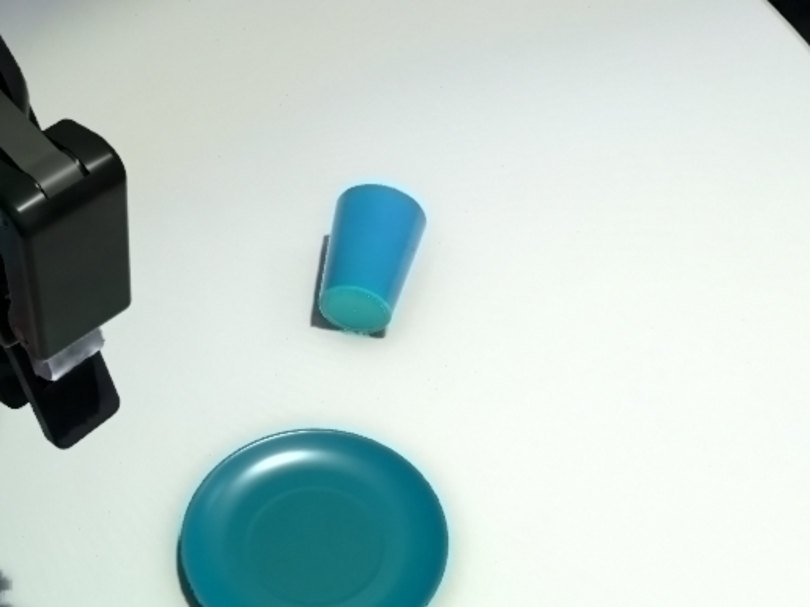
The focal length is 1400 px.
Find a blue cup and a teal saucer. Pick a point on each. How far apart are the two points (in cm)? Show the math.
Blue cup: at (351, 279), depth: about 56.5 cm
Teal saucer: at (351, 541), depth: about 51.4 cm
Offset in the image plane: about 9.7 cm
Depth offset = 56.5 - 51.4 = 5.1 cm
Total distance = sqrt(offset in the image plane^2 + depth offset^2) = sqrt(9.7^2 + 5.1^2) = 11.0 cm
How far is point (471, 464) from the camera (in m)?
0.543
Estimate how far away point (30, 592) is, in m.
0.506
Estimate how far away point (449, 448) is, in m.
0.548
